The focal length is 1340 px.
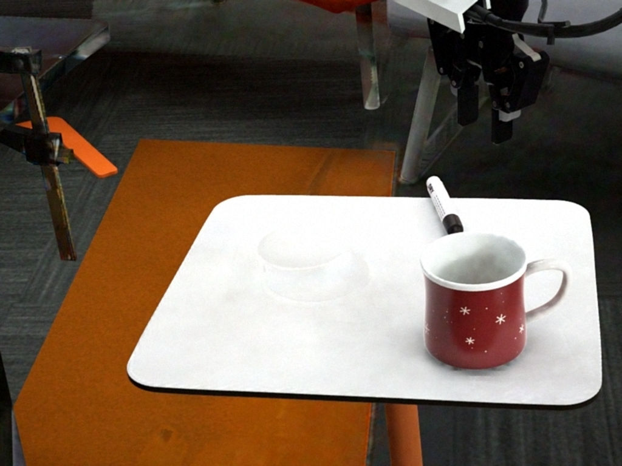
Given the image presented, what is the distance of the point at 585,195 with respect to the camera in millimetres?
2751

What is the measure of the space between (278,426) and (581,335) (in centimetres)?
102.5

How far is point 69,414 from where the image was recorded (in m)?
2.22

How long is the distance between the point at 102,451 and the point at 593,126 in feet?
4.75

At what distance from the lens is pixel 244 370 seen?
1188 mm

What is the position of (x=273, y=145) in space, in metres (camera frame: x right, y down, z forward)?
(-0.085, -0.199, 3.062)

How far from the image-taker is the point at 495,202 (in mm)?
1423

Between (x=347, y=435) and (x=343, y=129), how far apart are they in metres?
1.14

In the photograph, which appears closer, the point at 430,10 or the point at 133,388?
the point at 430,10

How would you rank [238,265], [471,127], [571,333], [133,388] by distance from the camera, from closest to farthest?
[571,333] → [238,265] → [133,388] → [471,127]

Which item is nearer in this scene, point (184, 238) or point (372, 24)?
point (184, 238)

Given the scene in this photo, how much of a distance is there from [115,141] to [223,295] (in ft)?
6.25

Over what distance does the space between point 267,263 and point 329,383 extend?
0.22 meters

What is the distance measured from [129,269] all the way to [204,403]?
48.9cm

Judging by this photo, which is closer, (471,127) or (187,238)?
(187,238)

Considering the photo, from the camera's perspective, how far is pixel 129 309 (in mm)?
2496

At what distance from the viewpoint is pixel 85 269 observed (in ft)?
8.65

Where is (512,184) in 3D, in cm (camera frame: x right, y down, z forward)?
(42.2, -10.1, 281.4)

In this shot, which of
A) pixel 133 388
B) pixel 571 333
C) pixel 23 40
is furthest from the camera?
pixel 133 388

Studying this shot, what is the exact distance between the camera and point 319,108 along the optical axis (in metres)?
3.22

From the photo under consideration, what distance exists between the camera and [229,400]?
87.53 inches

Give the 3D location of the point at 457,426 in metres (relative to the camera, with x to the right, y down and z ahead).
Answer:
(0.232, 0.306, 2.120)

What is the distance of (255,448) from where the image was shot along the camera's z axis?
210.8cm
